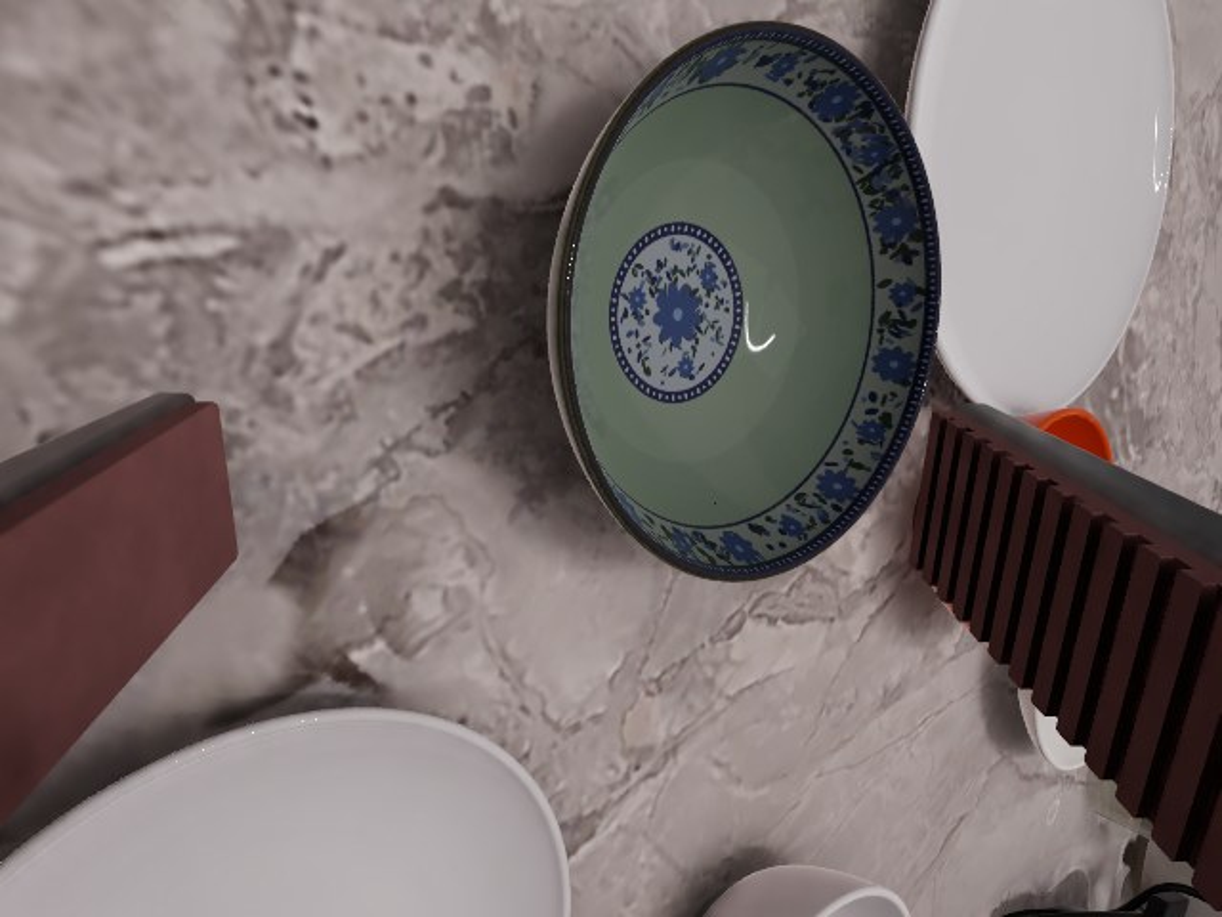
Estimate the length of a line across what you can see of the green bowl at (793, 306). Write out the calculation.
Real size ≈ 15.2 cm
Edge pixels: (744, 21), (744, 582)
Apparent size = 582 − 21 = 561 px
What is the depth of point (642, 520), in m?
0.226
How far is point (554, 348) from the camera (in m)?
0.191
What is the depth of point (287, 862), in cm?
21.8
